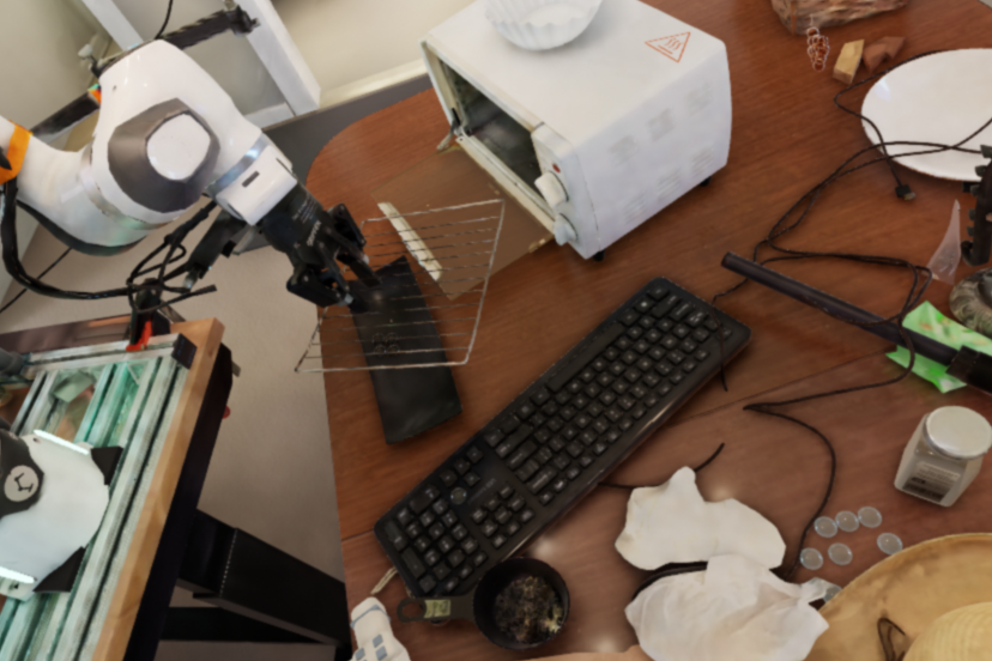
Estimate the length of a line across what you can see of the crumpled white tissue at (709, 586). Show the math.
Actual size ≈ 16.4 cm
Endpoints: (654, 660), (762, 516)
Size in the image = √((762 − 654)² + (660 − 516)²) = 180 px
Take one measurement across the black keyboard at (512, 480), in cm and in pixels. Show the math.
Actual size ≈ 44.7 cm
Endpoints: (402, 578), (710, 306)
Size in the image = √((710 − 402)² + (578 − 306)²) = 411 px
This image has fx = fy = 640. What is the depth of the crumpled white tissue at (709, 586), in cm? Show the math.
Distance from the camera = focal length × actual size ÷ size in the image = 640 × 16.4 ÷ 180 = 58.3 cm
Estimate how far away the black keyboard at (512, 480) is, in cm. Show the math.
Distance from the camera = focal length × actual size ÷ size in the image = 640 × 44.7 ÷ 411 = 69.6 cm
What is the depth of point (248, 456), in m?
1.810
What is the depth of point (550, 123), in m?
0.715
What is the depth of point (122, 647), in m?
0.728
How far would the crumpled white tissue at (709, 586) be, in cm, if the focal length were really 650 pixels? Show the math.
Distance from the camera = focal length × actual size ÷ size in the image = 650 × 16.4 ÷ 180 = 59.2 cm
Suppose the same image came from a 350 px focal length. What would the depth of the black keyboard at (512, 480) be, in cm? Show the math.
Distance from the camera = focal length × actual size ÷ size in the image = 350 × 44.7 ÷ 411 = 38.1 cm
